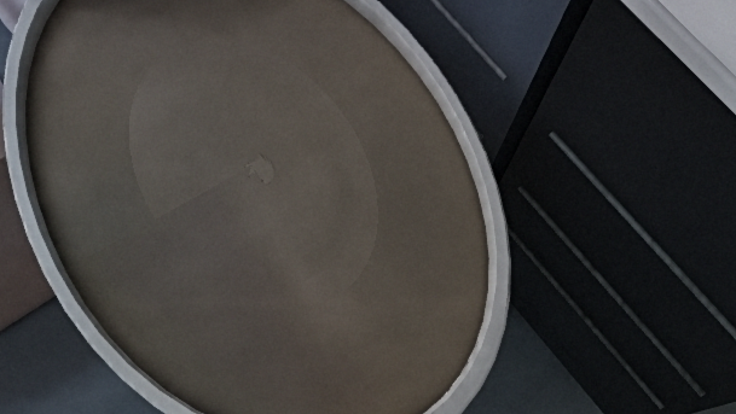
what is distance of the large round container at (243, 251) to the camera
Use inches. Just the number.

31.8

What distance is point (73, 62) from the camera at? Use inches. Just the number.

34.4

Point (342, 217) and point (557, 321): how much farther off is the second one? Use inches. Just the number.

15.3

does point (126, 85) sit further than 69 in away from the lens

Nope.

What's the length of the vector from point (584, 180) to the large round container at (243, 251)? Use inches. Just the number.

15.4

